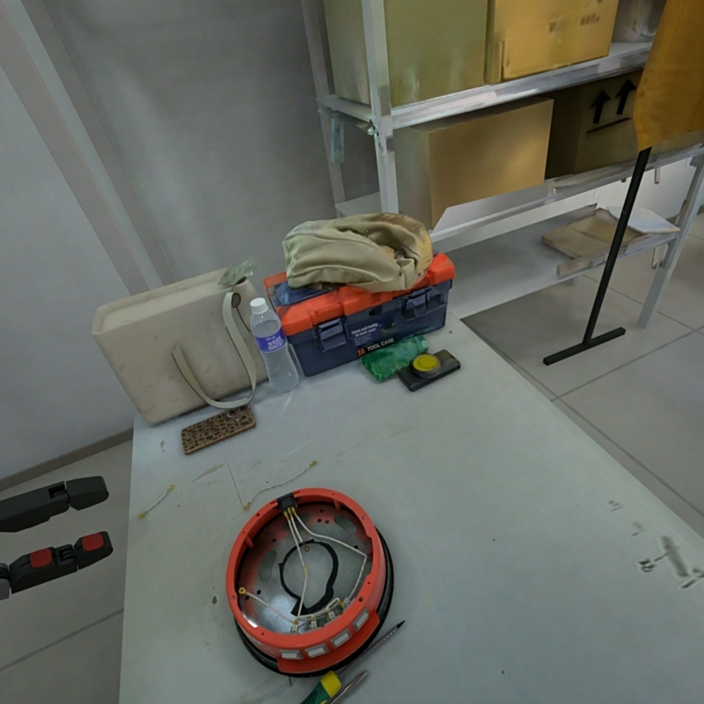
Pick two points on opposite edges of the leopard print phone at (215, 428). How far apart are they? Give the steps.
True size ~ 15.2 cm
Opposite edges: (181, 443), (252, 413)
Size in the image = sqrt((252 - 181)**2 + (443 - 413)**2) = 77 px
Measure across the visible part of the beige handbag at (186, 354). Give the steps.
True size ~ 27.0 cm
Opposite edges: (165, 285), (202, 405)
Size in the image = sqrt((202 - 165)**2 + (405 - 285)**2) = 126 px
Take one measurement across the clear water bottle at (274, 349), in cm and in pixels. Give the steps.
True size ~ 5.7 cm
Opposite edges: (261, 354), (286, 346)
Size in the image = sqrt((286 - 261)**2 + (354 - 346)**2) = 26 px
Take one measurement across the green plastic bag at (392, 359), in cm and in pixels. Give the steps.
True size ~ 14.8 cm
Opposite edges: (367, 369), (428, 347)
Size in the image = sqrt((428 - 367)**2 + (369 - 347)**2) = 65 px
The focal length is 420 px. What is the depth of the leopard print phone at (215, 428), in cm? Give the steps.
Distance from the camera = focal length * true size / size in the image = 420 * 15.2 / 77 = 82.9 cm
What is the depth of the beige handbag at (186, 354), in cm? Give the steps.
Distance from the camera = focal length * true size / size in the image = 420 * 27.0 / 126 = 90.0 cm
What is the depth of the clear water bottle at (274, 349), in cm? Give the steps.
Distance from the camera = focal length * true size / size in the image = 420 * 5.7 / 26 = 92.1 cm
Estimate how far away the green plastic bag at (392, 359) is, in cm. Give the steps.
Distance from the camera = focal length * true size / size in the image = 420 * 14.8 / 65 = 95.6 cm
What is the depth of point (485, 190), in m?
1.317
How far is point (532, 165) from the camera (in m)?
1.327
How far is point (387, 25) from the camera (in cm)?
98.2
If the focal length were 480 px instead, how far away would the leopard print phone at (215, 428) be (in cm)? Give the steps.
Distance from the camera = focal length * true size / size in the image = 480 * 15.2 / 77 = 94.8 cm
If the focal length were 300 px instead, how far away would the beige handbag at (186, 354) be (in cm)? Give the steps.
Distance from the camera = focal length * true size / size in the image = 300 * 27.0 / 126 = 64.3 cm
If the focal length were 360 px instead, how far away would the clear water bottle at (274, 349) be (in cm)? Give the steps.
Distance from the camera = focal length * true size / size in the image = 360 * 5.7 / 26 = 78.9 cm
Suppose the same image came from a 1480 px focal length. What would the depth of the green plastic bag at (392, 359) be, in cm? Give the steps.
Distance from the camera = focal length * true size / size in the image = 1480 * 14.8 / 65 = 337.0 cm
